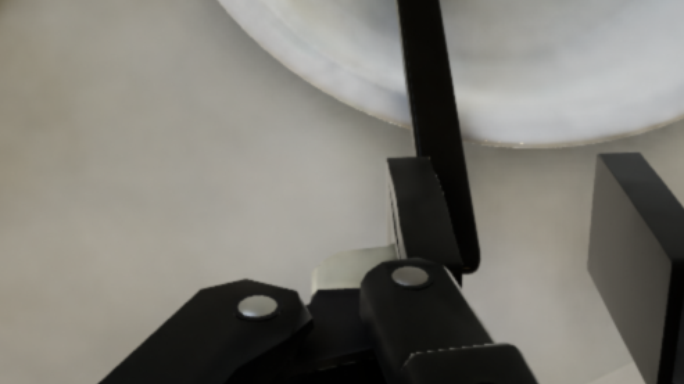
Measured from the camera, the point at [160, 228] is 0.211 m away.
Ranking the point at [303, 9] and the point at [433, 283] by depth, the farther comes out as the point at [303, 9].
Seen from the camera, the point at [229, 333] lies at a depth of 0.117 m.
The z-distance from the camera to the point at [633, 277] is 0.153 m.
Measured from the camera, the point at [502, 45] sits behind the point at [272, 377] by 0.104 m.
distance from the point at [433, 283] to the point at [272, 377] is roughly 0.023 m
